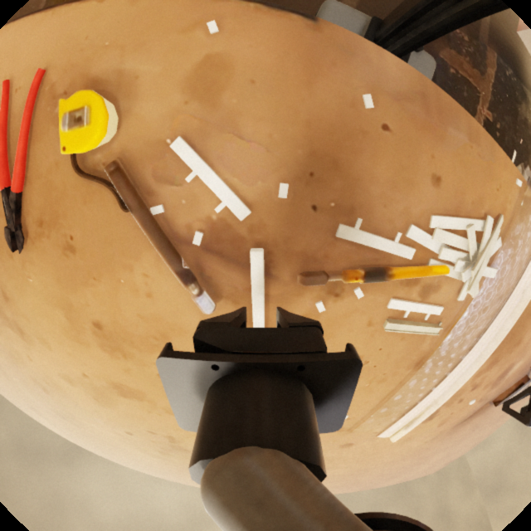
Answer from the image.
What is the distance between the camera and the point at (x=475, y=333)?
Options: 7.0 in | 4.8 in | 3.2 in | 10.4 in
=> 10.4 in
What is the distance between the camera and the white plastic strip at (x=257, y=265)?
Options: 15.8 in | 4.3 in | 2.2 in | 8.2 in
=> 8.2 in
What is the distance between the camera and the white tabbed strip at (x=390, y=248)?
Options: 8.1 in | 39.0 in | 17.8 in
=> 8.1 in
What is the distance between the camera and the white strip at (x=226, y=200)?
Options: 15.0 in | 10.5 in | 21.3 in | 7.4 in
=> 7.4 in
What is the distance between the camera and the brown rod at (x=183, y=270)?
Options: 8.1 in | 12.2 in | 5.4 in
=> 8.1 in
